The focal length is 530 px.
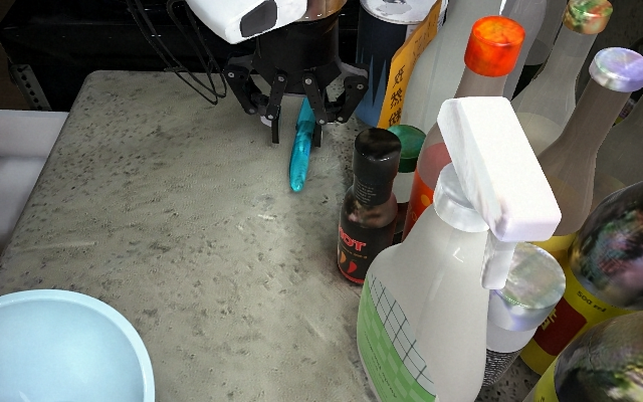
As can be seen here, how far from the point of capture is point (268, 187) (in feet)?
1.82

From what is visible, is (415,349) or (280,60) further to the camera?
(280,60)

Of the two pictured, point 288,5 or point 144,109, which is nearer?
point 288,5

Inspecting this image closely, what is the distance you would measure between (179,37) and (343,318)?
390 millimetres

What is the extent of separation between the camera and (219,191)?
549mm

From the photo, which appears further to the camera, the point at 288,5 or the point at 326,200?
the point at 326,200

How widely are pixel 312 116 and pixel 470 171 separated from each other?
0.41m

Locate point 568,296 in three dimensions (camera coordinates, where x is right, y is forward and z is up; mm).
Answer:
(166, 357, -64)

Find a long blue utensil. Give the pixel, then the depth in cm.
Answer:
[299,173], 55.0 cm

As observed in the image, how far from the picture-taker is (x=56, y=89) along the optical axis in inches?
27.49

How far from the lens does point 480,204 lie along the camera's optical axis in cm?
21.1

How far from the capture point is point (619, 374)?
10.27 inches

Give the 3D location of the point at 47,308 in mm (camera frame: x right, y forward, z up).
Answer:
(-200, 387, -78)

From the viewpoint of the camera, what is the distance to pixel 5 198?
2.307 feet

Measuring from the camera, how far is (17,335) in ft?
1.30

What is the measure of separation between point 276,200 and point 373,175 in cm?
18.9

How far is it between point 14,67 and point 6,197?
0.17 m

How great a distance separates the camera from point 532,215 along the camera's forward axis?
0.609ft
